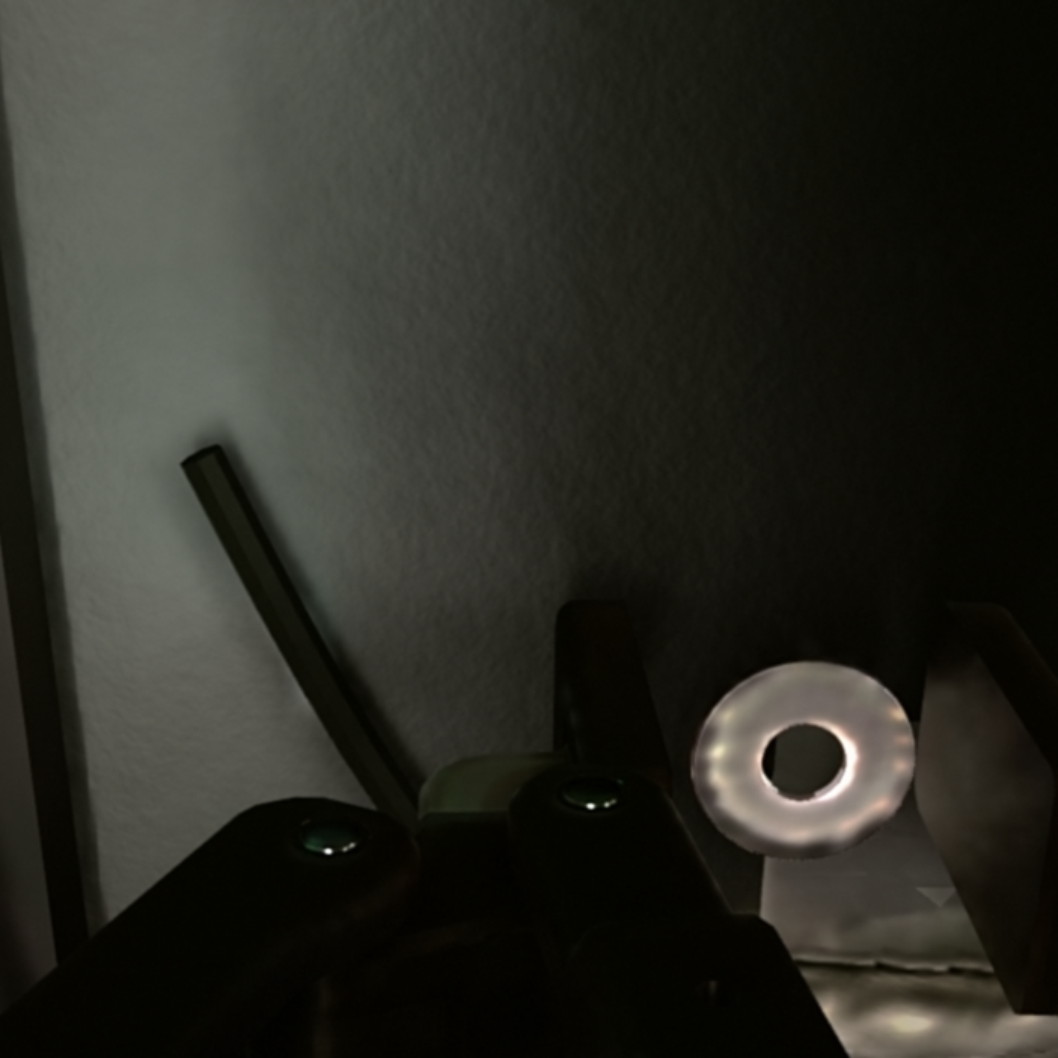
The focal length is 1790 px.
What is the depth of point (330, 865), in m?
0.117
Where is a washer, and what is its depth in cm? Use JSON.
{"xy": [822, 686], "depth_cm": 17.9}
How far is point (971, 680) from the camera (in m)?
0.157
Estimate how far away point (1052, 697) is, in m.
0.147
